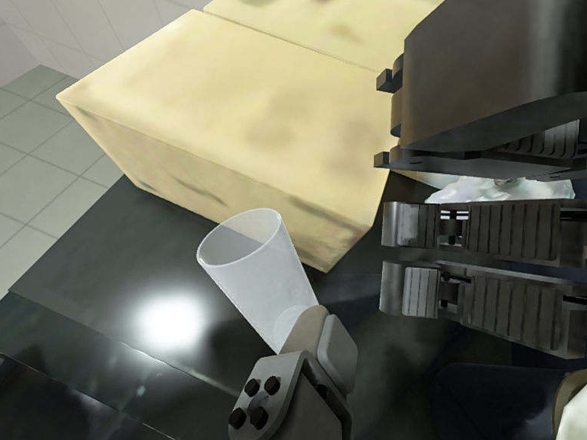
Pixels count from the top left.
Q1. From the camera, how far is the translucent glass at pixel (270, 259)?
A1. 163 millimetres, roughly.

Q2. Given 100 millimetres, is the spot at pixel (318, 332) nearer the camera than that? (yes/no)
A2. yes

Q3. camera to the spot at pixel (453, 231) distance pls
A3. I'd estimate 111 millimetres.

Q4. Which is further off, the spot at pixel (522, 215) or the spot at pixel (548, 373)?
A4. Probably the spot at pixel (548, 373).

